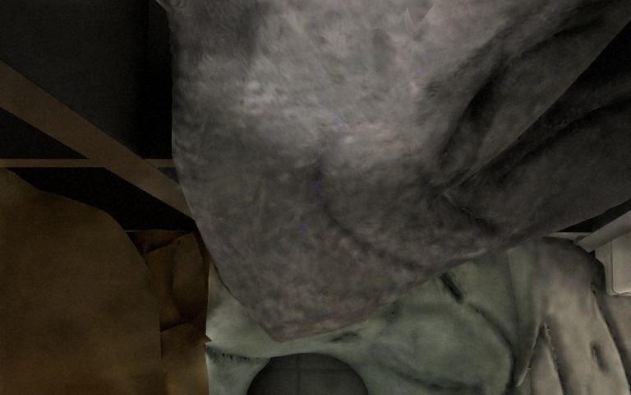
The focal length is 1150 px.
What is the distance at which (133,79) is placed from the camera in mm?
384

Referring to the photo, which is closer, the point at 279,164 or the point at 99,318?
the point at 279,164

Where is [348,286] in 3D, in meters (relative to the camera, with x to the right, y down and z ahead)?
(0.011, 0.029, 0.382)

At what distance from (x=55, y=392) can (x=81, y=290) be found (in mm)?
47

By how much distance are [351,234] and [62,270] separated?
17.6cm

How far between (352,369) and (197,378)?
7.69 inches

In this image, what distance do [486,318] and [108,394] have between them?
270 mm

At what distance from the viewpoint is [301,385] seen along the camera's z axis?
0.783 m

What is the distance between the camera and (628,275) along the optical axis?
0.656 m

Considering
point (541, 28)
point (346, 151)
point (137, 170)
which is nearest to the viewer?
point (541, 28)

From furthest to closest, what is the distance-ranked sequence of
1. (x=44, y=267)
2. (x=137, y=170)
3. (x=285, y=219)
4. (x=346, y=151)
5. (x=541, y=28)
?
(x=44, y=267)
(x=137, y=170)
(x=285, y=219)
(x=346, y=151)
(x=541, y=28)

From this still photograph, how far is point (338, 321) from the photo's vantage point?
39.0 cm

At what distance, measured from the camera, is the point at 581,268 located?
2.342ft

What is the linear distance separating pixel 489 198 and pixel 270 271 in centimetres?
7.5

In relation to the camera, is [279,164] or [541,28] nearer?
[541,28]

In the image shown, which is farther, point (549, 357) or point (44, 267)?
point (549, 357)

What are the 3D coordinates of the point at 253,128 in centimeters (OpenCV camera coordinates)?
(-1.9, -2.1, 35.0)

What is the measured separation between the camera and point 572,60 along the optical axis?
1.087 ft

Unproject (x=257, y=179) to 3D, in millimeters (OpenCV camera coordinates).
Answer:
(-18, -6, 360)

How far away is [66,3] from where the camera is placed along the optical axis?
31.0 centimetres

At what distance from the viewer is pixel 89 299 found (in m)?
0.505

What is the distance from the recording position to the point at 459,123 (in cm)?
34.7

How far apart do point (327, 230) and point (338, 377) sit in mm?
426
